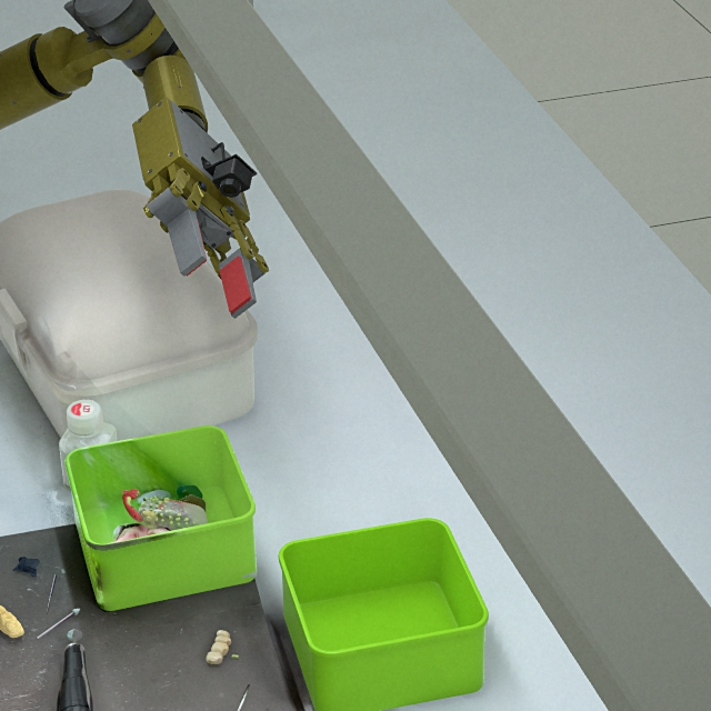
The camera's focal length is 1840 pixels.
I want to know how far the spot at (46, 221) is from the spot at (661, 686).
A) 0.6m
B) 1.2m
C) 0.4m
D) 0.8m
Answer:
B
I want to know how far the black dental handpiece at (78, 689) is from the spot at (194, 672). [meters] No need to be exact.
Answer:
0.1m
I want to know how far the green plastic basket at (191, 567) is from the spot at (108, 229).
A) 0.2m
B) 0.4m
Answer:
B
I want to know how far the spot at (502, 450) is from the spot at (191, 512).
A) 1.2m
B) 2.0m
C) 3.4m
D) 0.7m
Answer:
D
